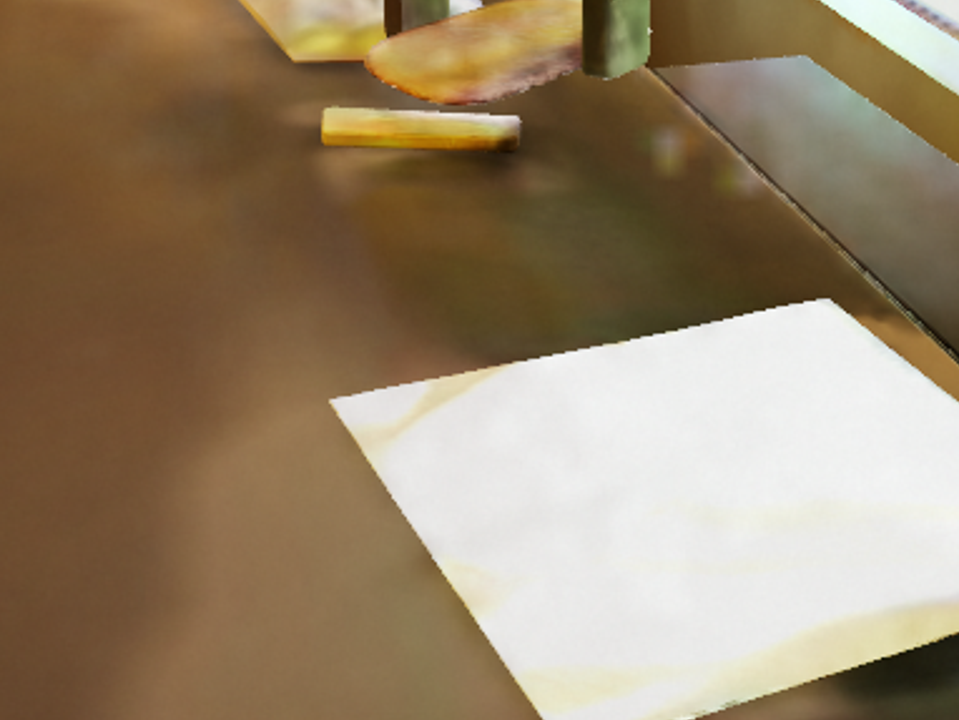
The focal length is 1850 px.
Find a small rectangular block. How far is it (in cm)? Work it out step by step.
Position in the image: (355, 124)
Endpoints: (321, 126), (519, 134)
Apparent span = sqrt((519 - 321)^2 + (134 - 126)^2) = 198 px
Actual span ≈ 8.6 cm
Distance from the camera = focal length * actual span / apparent span = 1850 * 8.6 / 198 = 80.4 cm
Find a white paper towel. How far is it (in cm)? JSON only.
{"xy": [648, 580], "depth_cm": 44.0}
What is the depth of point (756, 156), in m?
1.684
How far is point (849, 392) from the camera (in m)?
0.535
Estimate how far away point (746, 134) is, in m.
1.750
